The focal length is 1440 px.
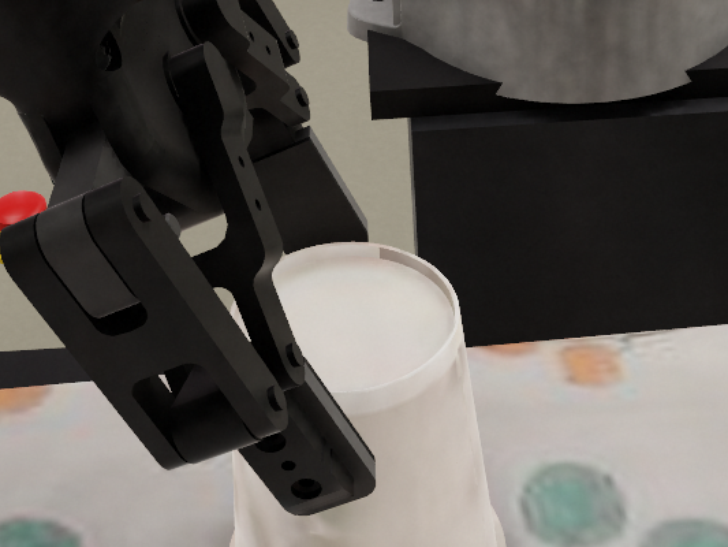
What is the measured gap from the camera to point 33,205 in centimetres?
107.5

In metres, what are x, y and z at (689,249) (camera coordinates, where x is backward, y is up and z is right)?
(-0.593, 0.010, 0.134)

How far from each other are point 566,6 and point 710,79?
0.067 meters

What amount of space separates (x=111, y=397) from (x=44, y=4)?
70 mm

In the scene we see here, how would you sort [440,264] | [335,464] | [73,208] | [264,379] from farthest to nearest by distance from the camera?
[440,264] → [335,464] → [264,379] → [73,208]

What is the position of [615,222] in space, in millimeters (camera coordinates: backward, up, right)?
(-583, 21, 102)

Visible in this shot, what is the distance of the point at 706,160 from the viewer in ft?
1.852

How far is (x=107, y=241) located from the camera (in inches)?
9.30

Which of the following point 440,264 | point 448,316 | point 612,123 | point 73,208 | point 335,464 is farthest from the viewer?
point 440,264

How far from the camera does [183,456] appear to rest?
26.6cm

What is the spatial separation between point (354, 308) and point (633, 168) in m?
0.254

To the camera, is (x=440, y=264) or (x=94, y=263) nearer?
(x=94, y=263)

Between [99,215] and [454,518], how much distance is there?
0.488ft

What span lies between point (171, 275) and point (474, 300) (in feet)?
1.229

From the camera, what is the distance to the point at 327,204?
366 mm

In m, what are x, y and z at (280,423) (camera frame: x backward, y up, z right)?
(-0.265, -0.028, -0.015)

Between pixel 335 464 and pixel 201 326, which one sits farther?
pixel 335 464

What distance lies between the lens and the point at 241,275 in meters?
0.277

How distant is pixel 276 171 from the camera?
359mm

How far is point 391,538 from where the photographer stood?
34.0 cm

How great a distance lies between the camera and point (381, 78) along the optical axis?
0.560 m

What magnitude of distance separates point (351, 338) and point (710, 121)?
0.879ft

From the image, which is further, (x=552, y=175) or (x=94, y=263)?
(x=552, y=175)
